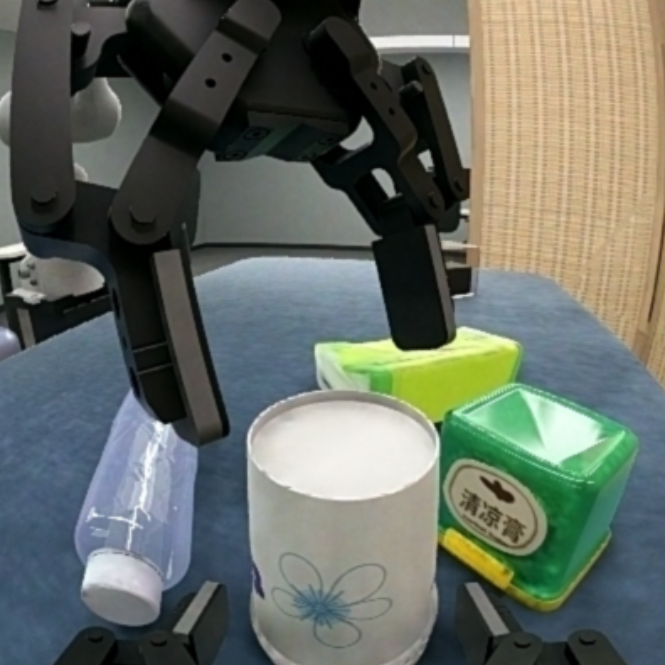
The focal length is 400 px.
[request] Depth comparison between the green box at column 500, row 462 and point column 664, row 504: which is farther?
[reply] Point column 664, row 504, by depth.
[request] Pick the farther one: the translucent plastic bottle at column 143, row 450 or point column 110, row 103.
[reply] That would be point column 110, row 103.
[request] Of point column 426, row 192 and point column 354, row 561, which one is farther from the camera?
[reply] The more distant is point column 426, row 192.
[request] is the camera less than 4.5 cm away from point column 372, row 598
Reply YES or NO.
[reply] NO
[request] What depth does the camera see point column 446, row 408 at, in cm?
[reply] Close to 28.3 cm.
